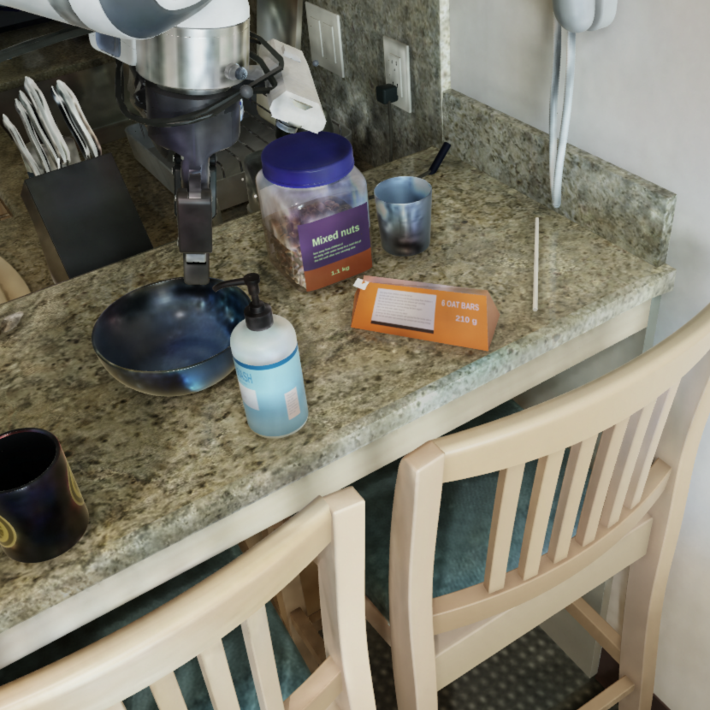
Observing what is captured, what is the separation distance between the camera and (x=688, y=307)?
110.7cm

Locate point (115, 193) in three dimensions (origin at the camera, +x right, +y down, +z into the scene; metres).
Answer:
(-0.349, -0.236, 1.270)

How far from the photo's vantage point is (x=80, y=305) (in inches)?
45.10

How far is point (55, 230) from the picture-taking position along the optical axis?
1234 mm

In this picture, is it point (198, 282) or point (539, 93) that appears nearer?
point (198, 282)

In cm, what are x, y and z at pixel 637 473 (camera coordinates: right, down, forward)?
(35.0, 14.7, 105.5)

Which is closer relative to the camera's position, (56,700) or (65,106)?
(56,700)

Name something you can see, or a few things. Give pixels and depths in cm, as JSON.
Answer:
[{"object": "jar", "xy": [324, 236], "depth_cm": 107.6}, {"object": "wooden chair", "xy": [440, 540], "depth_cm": 120.7}, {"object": "knife", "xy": [47, 117], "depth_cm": 123.9}, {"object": "black mug", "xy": [31, 459], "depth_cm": 83.8}]

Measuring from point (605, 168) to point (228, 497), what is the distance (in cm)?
64.5

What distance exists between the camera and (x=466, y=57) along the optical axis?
129.6 centimetres

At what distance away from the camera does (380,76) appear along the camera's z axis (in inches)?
58.68

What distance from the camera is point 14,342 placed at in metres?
1.09

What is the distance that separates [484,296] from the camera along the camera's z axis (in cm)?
100.9

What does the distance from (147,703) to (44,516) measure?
388mm

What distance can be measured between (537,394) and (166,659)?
0.92 meters

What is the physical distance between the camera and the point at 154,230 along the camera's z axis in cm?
151.6

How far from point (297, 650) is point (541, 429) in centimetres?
50.5

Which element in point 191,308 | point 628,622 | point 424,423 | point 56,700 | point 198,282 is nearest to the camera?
point 56,700
